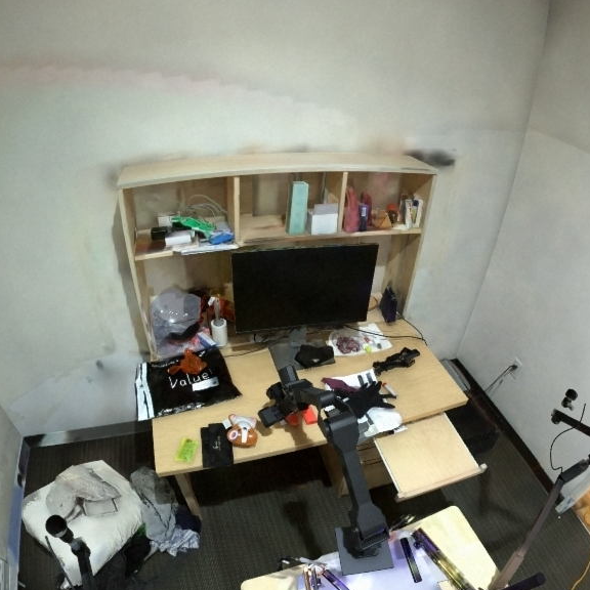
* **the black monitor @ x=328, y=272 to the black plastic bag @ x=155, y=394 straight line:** 0.80 metres
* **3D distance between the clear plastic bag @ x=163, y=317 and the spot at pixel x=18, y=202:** 0.79 metres
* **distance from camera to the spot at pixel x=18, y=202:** 1.25 metres
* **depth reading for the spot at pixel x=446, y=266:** 2.09 metres
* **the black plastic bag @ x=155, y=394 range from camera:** 1.37 metres
